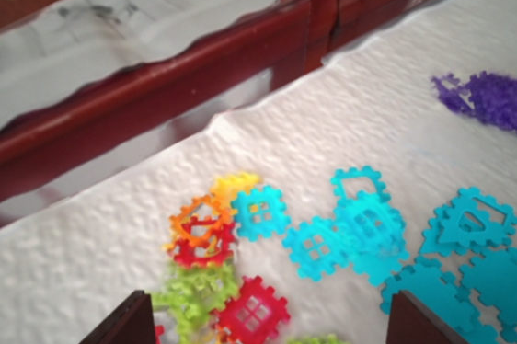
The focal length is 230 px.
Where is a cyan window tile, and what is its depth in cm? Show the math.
Pixel: (245, 214)
Edges: (233, 219), (286, 206)
Apparent size = √((286 - 233)² + (219 - 206)²) = 55 px
Physical size ≈ 5.5 cm
Distance = focal length · physical size / apparent size = 230 · 5.5 / 55 = 23.0 cm
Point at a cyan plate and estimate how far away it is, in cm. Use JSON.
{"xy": [499, 274], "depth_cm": 19.6}
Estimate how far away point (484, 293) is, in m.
0.190
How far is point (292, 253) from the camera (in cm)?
21.8
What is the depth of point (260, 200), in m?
0.241
